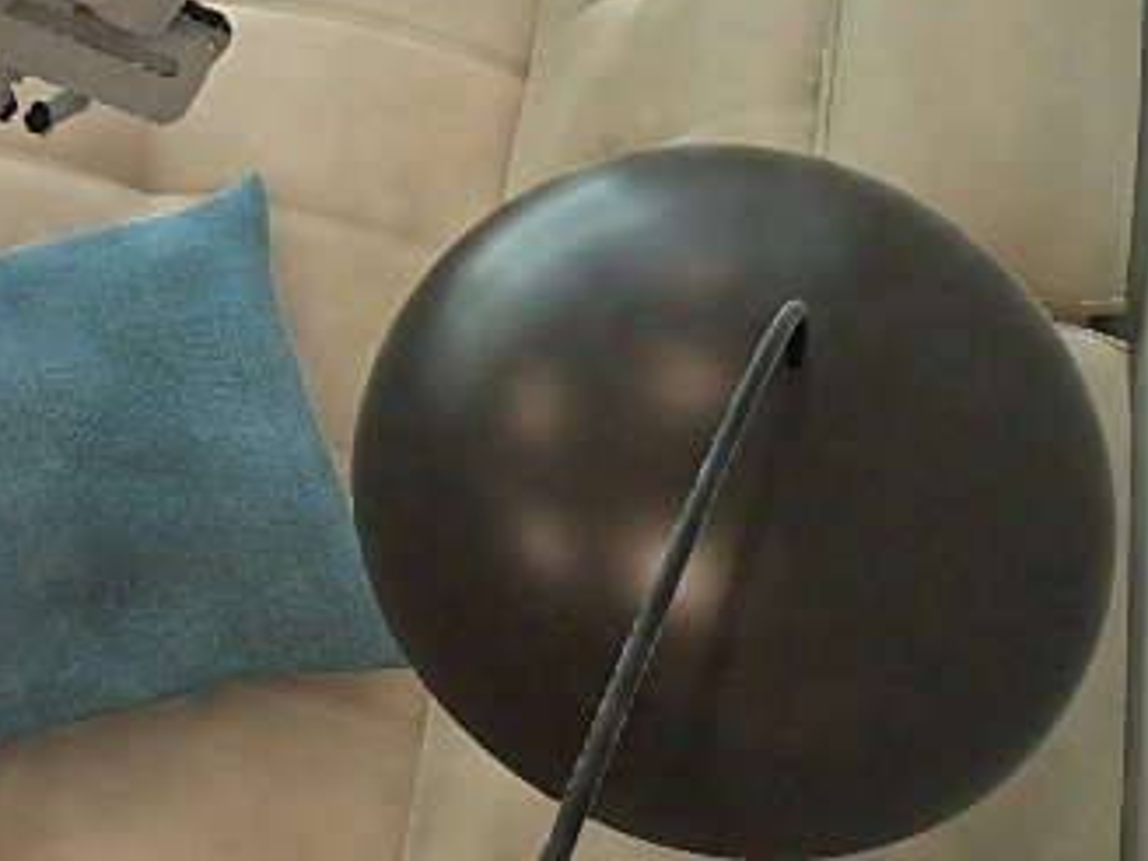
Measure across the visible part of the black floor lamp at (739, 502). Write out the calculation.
Actual size ≈ 36.5 cm
Opposite edges: (353, 502), (1115, 502)
Apparent size = 1115 - 353 = 762 px
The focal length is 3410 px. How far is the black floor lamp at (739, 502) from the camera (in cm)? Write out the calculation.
Depth = focal length · actual size / apparent size = 3410 · 36.5 / 762 = 163.3 cm
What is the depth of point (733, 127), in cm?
245.0
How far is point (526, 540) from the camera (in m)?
1.568
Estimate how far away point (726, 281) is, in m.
1.606
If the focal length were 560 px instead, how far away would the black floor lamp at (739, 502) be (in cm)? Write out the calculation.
Depth = focal length · actual size / apparent size = 560 · 36.5 / 762 = 26.8 cm
